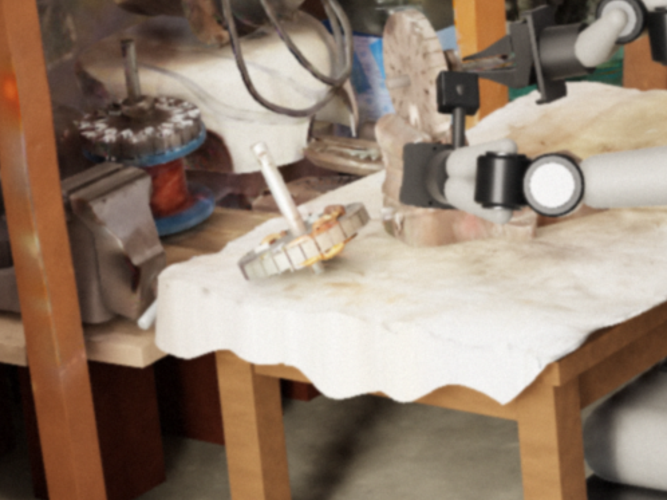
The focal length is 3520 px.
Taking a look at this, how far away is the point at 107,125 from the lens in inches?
165.89

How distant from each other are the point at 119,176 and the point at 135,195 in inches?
1.19

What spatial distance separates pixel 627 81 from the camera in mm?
4504

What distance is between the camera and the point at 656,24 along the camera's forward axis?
375.6 cm

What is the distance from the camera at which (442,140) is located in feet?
12.627

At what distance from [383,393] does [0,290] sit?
1.735 ft

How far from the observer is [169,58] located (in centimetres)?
436.0

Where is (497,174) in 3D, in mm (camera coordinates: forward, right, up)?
(3536, 165, 75)

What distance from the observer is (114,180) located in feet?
12.899

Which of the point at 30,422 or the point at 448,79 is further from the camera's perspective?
the point at 30,422

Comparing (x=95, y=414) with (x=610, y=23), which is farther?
(x=95, y=414)

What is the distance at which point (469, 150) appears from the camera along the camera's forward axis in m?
3.579

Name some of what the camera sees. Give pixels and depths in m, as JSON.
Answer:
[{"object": "stator core", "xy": [336, 219], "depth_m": 3.768}]

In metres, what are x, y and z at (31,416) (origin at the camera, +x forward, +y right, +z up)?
(4.126, -0.354, -0.195)

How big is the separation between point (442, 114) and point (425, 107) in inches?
1.27

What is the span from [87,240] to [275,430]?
0.301m

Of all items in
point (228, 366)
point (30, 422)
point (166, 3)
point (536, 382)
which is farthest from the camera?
point (166, 3)

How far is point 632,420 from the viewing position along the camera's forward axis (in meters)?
3.751
